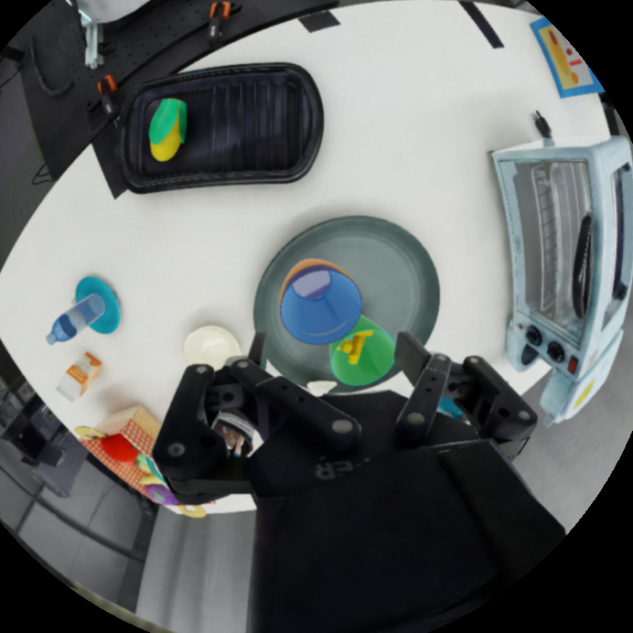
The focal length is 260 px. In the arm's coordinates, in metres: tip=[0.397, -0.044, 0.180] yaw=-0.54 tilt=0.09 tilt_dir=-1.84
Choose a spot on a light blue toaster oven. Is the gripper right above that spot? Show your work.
Light blue toaster oven: pixel (570, 287)
Spot straight below the gripper: (310, 277)
Error right in the picture ≈ 0.330 m
Error up in the picture ≈ 0.031 m, ignoring height (the point only appears below the landing spot because of the viewpoint)
Picture right, in the arm's axes = (cos(yaw), sin(yaw)) = (cos(-0.54), sin(-0.54)) = (0.858, -0.514)
Picture up, in the arm's axes = (-sin(yaw), cos(yaw)) = (0.514, 0.858)
Move = error right · picture right + error up · picture up = 0.330 · (0.858, -0.514) + 0.031 · (0.514, 0.858) = (0.299, -0.143) m
Target = tip + move = (0.397, -0.044) + (0.299, -0.143) = (0.696, -0.187) m
Length of the move = √(0.299² + (-0.143)²) = 0.331 m
Lined up (within 0.02 m)? 0.331 ≥ 0.02, so no
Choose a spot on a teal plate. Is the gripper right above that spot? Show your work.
Teal plate: pixel (102, 326)
Spot straight below the gripper: (310, 277)
Error right in the picture ≈ -0.330 m
Error up in the picture ≈ -0.087 m
Picture right, in the arm's axes = (cos(yaw), sin(yaw)) = (cos(-0.54), sin(-0.54)) = (0.858, -0.514)
Picture up, in the arm's axes = (-sin(yaw), cos(yaw)) = (0.514, 0.858)
Move = error right · picture right + error up · picture up = -0.330 · (0.858, -0.514) + (-0.087) · (0.514, 0.858) = (-0.328, 0.095) m
Target = tip + move = (0.397, -0.044) + (-0.328, 0.095) = (0.069, 0.051) m
Length of the move = √((-0.328)² + 0.095²) = 0.341 m
Lined up (within 0.02 m)? 0.341 ≥ 0.02, so no
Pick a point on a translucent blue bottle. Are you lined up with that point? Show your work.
Translucent blue bottle: pixel (86, 309)
Spot straight below the gripper: (310, 277)
Error right in the picture ≈ -0.316 m
Error up in the picture ≈ -0.039 m
Picture right, in the arm's axes = (cos(yaw), sin(yaw)) = (cos(-0.54), sin(-0.54)) = (0.858, -0.514)
Picture up, in the arm's axes = (-sin(yaw), cos(yaw)) = (0.514, 0.858)
Move = error right · picture right + error up · picture up = -0.316 · (0.858, -0.514) + (-0.039) · (0.514, 0.858) = (-0.291, 0.129) m
Target = tip + move = (0.397, -0.044) + (-0.291, 0.129) = (0.106, 0.085) m
Length of the move = √((-0.291)² + 0.129²) = 0.318 m
Lined up (within 0.02 m)? 0.318 ≥ 0.02, so no
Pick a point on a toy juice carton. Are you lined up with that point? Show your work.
Toy juice carton: pixel (78, 372)
Spot straight below the gripper: (310, 277)
Error right in the picture ≈ -0.381 m
Error up in the picture ≈ -0.155 m
Picture right, in the arm's axes = (cos(yaw), sin(yaw)) = (cos(-0.54), sin(-0.54)) = (0.858, -0.514)
Picture up, in the arm's axes = (-sin(yaw), cos(yaw)) = (0.514, 0.858)
Move = error right · picture right + error up · picture up = -0.381 · (0.858, -0.514) + (-0.155) · (0.514, 0.858) = (-0.407, 0.063) m
Target = tip + move = (0.397, -0.044) + (-0.407, 0.063) = (-0.010, 0.019) m
Length of the move = √((-0.407)² + 0.063²) = 0.412 m
Lined up (within 0.02 m)? 0.412 ≥ 0.02, so no
